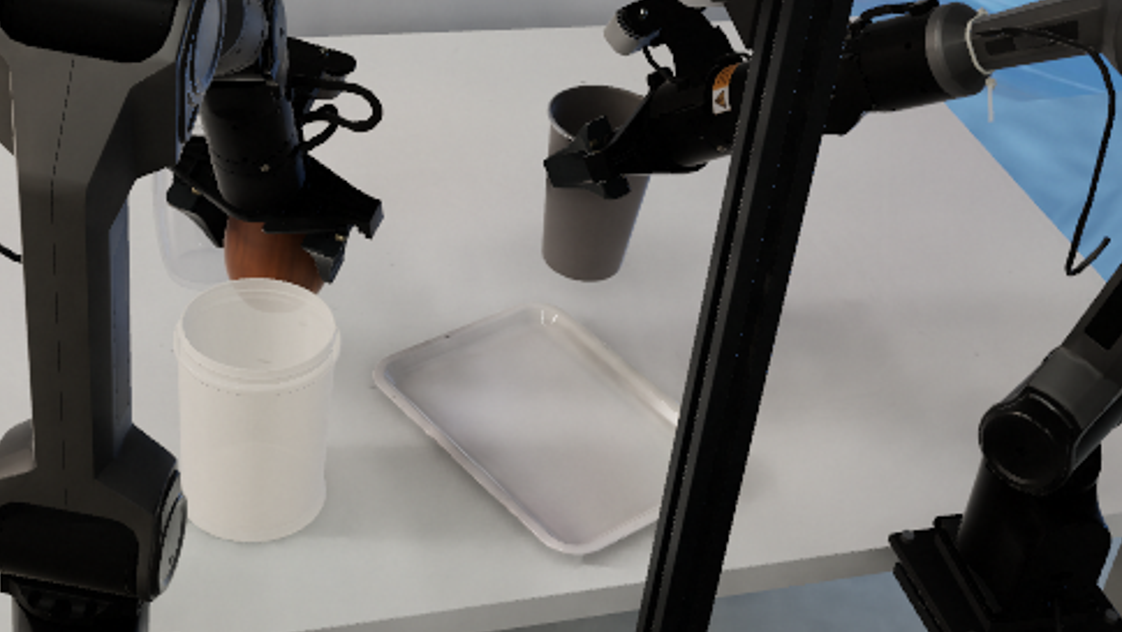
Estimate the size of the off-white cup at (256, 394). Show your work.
Actual span ~ 16.9 cm
Edges: (256, 278), (256, 541)
Span in pixels = 541 - 278 = 263 px
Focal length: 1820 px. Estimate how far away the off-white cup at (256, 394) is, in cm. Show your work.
Depth = focal length * actual span / span in pixels = 1820 * 16.9 / 263 = 117.0 cm
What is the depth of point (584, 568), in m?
1.19
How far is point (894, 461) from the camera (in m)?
1.32
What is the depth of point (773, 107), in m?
0.83
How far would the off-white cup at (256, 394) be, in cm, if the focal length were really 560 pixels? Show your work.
Depth = focal length * actual span / span in pixels = 560 * 16.9 / 263 = 36.0 cm
